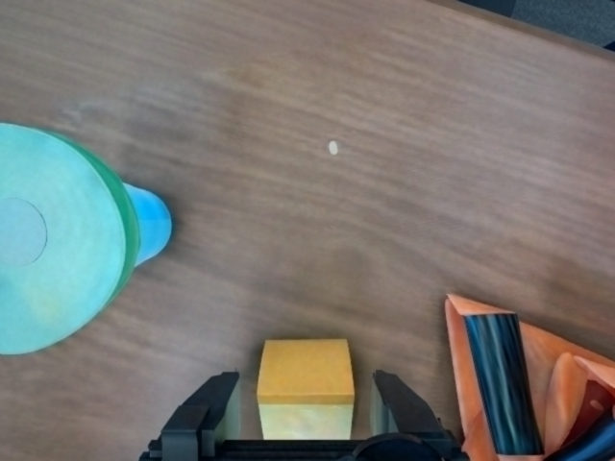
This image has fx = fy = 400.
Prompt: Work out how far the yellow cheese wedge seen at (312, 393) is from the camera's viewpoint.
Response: The depth of the yellow cheese wedge seen at (312, 393) is 5.9 in.

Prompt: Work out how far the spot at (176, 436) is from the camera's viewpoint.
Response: The depth of the spot at (176, 436) is 4.5 in.

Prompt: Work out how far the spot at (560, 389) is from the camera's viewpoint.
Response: The depth of the spot at (560, 389) is 5.8 in.

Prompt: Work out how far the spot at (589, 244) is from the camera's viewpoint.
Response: The depth of the spot at (589, 244) is 7.1 in.

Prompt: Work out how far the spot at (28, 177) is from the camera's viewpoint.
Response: The depth of the spot at (28, 177) is 4.0 in.

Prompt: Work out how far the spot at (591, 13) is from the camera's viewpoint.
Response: The depth of the spot at (591, 13) is 36.2 in.

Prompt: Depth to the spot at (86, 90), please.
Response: In this image, the depth of the spot at (86, 90) is roughly 7.0 in.

